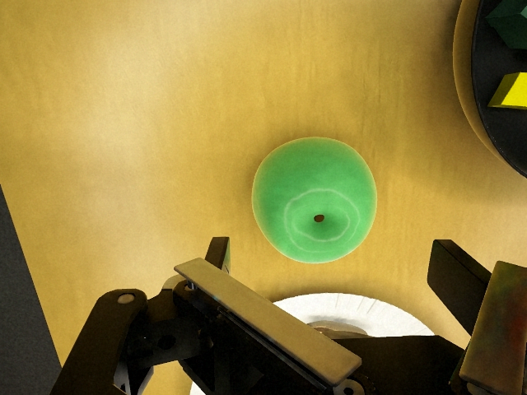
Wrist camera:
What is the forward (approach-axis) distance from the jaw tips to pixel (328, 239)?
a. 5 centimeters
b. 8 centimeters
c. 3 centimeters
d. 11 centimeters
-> c
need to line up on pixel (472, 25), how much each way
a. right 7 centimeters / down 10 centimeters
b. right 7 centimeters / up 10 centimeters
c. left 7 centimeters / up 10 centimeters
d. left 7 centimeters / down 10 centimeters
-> b
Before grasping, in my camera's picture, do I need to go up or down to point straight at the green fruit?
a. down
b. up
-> b
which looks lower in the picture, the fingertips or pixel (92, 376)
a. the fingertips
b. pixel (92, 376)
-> b
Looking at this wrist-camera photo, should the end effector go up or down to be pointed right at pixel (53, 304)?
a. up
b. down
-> b
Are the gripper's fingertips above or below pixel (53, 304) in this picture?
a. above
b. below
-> a
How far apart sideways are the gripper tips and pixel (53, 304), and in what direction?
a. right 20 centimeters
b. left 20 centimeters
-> b
